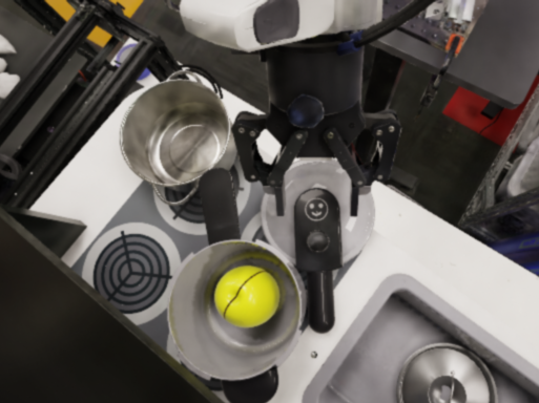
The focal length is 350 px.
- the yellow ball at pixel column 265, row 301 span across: 6 centimetres
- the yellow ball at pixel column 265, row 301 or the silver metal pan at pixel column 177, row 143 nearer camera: the yellow ball
